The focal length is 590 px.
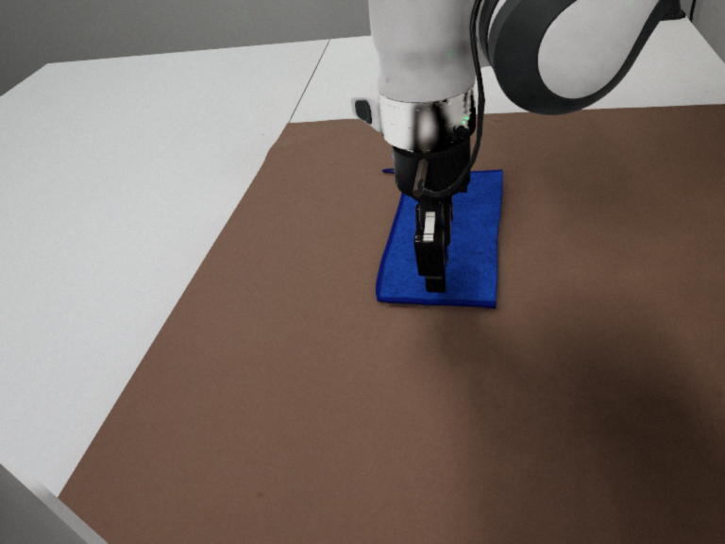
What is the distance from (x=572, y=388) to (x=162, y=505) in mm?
396

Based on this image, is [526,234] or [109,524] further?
[526,234]

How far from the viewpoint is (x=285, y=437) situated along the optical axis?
565 mm

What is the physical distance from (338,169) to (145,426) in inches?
20.27

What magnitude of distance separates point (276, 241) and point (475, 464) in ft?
1.411

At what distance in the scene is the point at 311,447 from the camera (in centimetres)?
55.3

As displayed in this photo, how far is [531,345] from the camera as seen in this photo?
2.020 feet

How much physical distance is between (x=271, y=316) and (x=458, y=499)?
0.312m

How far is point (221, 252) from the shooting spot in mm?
816

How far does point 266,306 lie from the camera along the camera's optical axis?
28.20 inches

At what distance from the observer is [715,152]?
0.853 meters

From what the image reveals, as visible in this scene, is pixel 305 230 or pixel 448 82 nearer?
pixel 448 82

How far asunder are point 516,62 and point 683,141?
619mm

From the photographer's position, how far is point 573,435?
0.528 meters

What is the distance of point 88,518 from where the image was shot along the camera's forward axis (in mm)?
526

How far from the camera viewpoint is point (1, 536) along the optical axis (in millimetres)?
44

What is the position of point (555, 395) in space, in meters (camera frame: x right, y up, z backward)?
(0.186, -0.118, -0.564)

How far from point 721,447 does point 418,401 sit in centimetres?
26.4

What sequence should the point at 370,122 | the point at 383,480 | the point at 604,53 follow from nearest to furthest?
the point at 604,53 → the point at 383,480 → the point at 370,122

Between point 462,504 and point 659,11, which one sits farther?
point 462,504

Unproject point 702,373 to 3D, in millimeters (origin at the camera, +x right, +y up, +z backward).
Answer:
(326, -97, -562)

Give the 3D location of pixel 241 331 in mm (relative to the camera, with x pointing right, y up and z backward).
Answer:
(-142, -69, -688)

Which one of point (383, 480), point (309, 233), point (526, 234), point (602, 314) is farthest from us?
point (309, 233)
